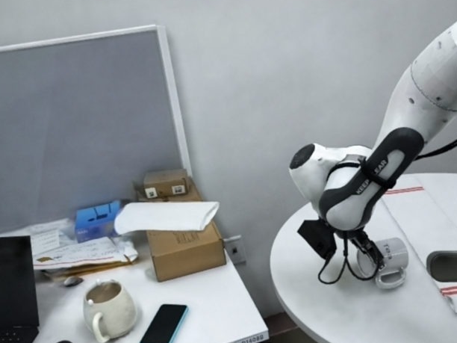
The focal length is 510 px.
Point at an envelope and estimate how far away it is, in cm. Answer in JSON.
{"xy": [103, 255], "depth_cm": 138.3}
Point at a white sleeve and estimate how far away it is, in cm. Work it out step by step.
Position in the image: (175, 220)
Edges: (114, 219), (214, 213)
Size in the image = sqrt((214 - 114)**2 + (219 - 213)**2) = 100 px
Physical size ~ 28.6 cm
Distance from the camera = focal length * physical size / size in the image = 510 * 28.6 / 100 = 145.9 cm
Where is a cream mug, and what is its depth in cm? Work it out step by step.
Position in the image: (104, 314)
Edges: (90, 286), (125, 333)
Size in the image = sqrt((125 - 90)**2 + (333 - 286)**2) = 59 px
Physical size ~ 13.2 cm
Distance from the camera = focal length * physical size / size in the image = 510 * 13.2 / 59 = 114.1 cm
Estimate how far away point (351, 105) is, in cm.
183.2
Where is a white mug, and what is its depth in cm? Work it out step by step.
Position in the image: (397, 255)
Edges: (390, 238), (393, 287)
Size in the image = sqrt((393 - 390)**2 + (287 - 238)**2) = 49 px
Physical size ~ 11.8 cm
Distance from the camera = focal length * physical size / size in the image = 510 * 11.8 / 49 = 122.8 cm
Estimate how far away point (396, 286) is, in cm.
118.9
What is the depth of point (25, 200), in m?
1.544
